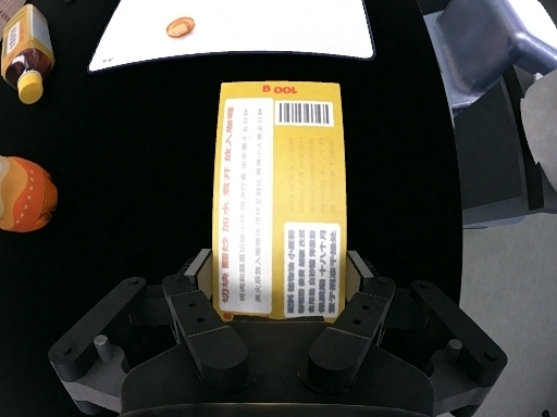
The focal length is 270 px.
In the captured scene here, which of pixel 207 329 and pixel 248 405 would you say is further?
pixel 207 329

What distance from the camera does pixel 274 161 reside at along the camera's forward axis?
149 millimetres

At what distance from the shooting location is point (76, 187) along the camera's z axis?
193 mm

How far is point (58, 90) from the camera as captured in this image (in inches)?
8.26

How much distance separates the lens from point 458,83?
363 millimetres

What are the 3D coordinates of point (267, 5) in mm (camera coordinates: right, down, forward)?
(-12, -206, 215)

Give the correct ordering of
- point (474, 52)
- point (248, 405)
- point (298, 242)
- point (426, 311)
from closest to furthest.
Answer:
point (248, 405) → point (426, 311) → point (298, 242) → point (474, 52)

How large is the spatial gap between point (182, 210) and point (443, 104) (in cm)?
24.9

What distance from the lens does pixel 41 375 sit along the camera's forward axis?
165 millimetres

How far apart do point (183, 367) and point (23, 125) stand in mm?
352

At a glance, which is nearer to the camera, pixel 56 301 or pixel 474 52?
pixel 56 301

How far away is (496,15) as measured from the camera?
0.734 feet

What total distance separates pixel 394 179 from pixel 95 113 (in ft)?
0.909

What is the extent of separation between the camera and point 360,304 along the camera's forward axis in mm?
80

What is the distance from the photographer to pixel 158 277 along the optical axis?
0.600 ft

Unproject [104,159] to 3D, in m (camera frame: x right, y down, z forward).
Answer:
(-0.153, -0.044, 0.196)

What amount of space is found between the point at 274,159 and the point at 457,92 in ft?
1.414
